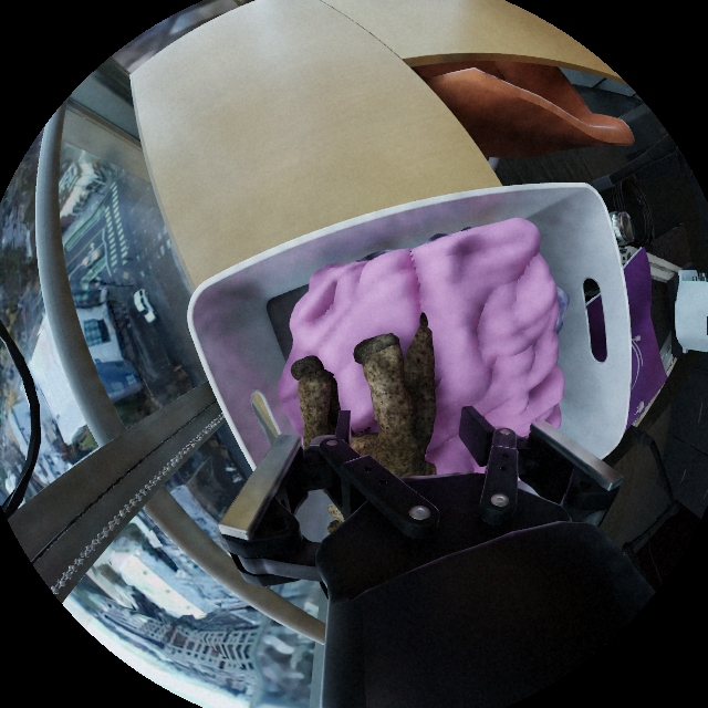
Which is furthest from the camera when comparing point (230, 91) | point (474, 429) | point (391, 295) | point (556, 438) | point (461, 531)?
point (230, 91)

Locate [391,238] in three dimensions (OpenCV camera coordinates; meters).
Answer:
(0.032, -0.099, 0.212)

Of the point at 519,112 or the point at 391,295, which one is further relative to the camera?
the point at 519,112

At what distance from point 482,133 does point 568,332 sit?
0.480 m

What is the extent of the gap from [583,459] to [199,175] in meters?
0.483

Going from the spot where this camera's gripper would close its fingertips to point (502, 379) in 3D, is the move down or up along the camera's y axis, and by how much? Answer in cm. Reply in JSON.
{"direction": "up", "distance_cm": 2.3}

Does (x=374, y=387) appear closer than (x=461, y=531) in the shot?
No

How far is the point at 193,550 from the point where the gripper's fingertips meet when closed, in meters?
0.260

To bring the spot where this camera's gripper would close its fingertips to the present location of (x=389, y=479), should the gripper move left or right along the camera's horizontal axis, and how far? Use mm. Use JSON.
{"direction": "left", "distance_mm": 22}

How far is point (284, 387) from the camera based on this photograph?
21.4 cm

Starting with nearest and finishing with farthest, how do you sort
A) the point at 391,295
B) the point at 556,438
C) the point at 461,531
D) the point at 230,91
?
the point at 461,531
the point at 556,438
the point at 391,295
the point at 230,91

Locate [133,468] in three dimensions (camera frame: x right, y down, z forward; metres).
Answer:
(-0.191, 0.099, 0.158)

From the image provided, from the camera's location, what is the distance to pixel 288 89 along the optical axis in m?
0.250

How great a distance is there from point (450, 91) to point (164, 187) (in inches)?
19.64

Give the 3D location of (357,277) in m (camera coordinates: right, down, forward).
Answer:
(0.002, -0.049, 0.165)

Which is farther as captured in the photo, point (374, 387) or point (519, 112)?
point (519, 112)

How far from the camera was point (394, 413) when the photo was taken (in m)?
0.145

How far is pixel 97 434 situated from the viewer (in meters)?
0.159

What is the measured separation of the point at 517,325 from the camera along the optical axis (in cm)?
16.0

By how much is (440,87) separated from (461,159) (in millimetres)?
198

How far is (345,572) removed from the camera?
1.97 inches

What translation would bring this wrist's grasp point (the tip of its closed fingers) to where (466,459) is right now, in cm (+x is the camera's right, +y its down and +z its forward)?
(6.6, 5.2, 4.3)

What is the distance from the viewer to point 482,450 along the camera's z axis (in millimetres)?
121

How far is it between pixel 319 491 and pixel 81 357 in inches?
11.83

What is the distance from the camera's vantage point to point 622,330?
0.565 ft

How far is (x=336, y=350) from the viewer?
0.169 metres

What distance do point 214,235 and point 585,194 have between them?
0.434m
